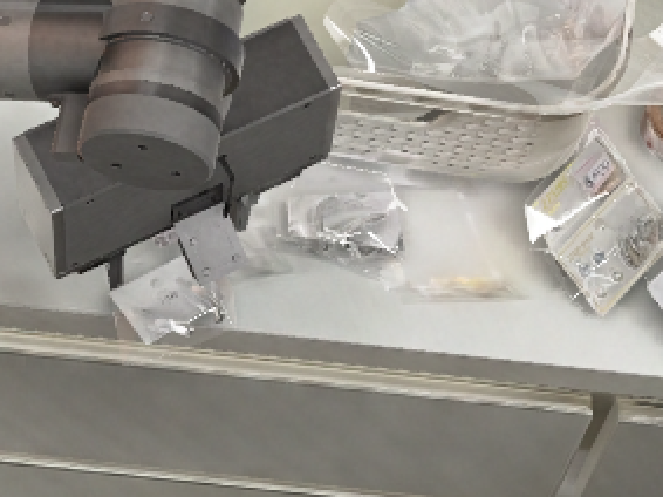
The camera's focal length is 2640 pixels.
Of the surface at (104, 116) and the surface at (455, 214), the one in front from the camera's view is the surface at (104, 116).
The camera's distance to the surface at (540, 130) comes out to 1.4 metres.
Along the camera's viewing axis, the surface at (479, 280) is 1.4 metres out.
The depth at the plastic bag seen at (502, 10) is 1.4 metres.
The surface at (104, 116) and the surface at (455, 214) are 0.4 metres apart.
From the lens, the surface at (195, 266) is about 1.3 metres away.
The depth at the surface at (483, 188) is 1.5 metres.
The camera's distance to the surface at (315, 402) comes out to 1.5 metres.
